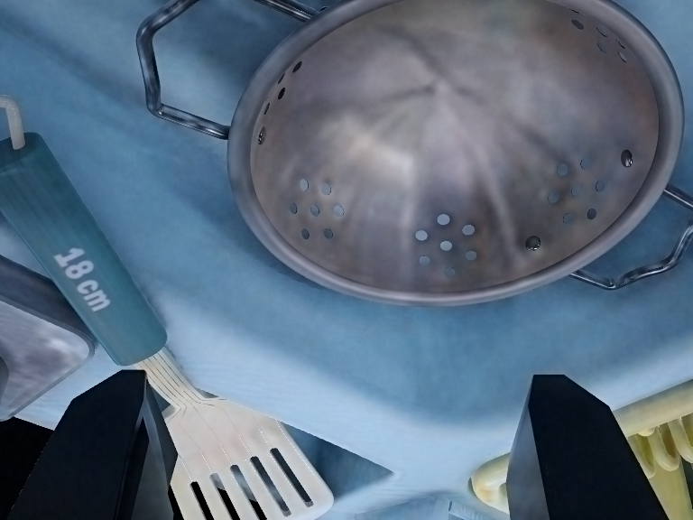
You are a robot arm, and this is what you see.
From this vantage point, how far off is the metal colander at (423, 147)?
Roughly 215 mm from the viewpoint.
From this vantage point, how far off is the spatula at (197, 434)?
Roughly 233 mm from the viewpoint.
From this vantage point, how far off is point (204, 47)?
Roughly 200 mm from the viewpoint.
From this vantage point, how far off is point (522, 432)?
Roughly 116 mm from the viewpoint.
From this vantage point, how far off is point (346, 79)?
Roughly 196 mm from the viewpoint.
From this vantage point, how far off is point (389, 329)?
Roughly 240 mm from the viewpoint.
